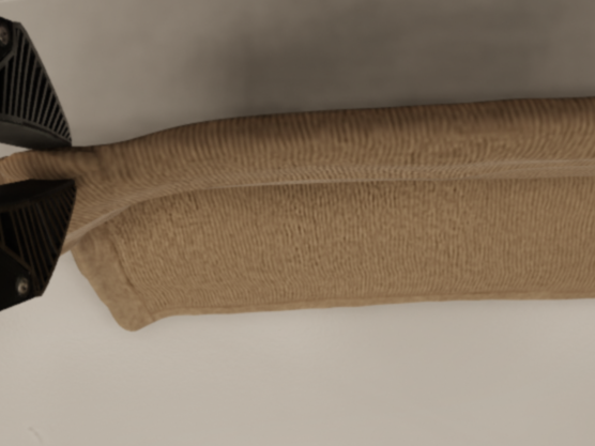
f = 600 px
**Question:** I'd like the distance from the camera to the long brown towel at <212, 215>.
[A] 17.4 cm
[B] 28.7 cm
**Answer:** [B] 28.7 cm

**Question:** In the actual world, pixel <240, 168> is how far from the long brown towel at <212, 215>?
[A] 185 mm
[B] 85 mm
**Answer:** [B] 85 mm

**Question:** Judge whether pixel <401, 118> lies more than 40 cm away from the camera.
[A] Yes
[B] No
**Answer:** [B] No

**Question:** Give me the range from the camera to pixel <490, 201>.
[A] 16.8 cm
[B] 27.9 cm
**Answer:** [B] 27.9 cm

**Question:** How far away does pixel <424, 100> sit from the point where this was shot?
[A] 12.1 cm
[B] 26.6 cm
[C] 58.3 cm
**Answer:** [B] 26.6 cm

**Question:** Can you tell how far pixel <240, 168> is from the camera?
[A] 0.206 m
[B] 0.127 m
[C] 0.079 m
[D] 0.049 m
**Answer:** [A] 0.206 m

